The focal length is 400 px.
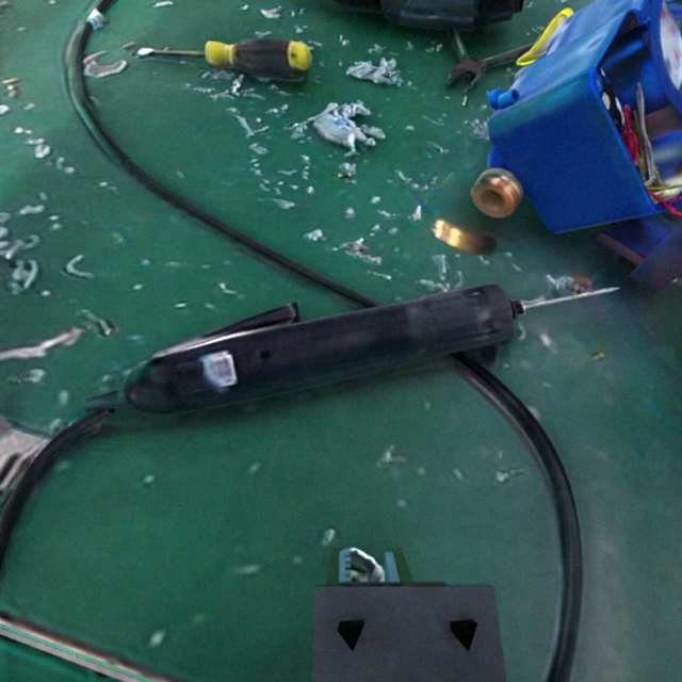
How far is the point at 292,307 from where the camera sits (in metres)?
0.214

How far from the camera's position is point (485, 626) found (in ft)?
0.190

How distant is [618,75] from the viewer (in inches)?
8.90

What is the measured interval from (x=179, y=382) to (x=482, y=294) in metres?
0.159

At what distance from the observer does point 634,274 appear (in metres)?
0.249

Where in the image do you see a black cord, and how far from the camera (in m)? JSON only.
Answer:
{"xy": [572, 621], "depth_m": 0.174}

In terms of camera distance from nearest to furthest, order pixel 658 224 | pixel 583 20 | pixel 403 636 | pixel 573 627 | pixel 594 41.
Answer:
pixel 403 636 → pixel 573 627 → pixel 594 41 → pixel 583 20 → pixel 658 224

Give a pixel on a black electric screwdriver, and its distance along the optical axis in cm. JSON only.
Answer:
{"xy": [419, 334], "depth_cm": 20.5}

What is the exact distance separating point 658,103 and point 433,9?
0.803 ft

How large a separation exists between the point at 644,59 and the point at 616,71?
0.013m

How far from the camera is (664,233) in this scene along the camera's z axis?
27.0 cm

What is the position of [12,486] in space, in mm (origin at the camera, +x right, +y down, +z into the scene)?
(-170, 75, 206)

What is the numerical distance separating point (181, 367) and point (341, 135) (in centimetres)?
23.5

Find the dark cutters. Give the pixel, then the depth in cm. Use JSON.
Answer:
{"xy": [477, 67], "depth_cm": 36.1}

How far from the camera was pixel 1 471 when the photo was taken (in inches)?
8.24

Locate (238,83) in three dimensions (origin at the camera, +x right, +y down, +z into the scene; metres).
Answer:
(-0.094, -0.235, 0.365)

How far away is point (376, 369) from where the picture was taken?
0.211 m

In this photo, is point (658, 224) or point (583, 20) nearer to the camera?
point (583, 20)

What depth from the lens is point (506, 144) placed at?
23.2cm
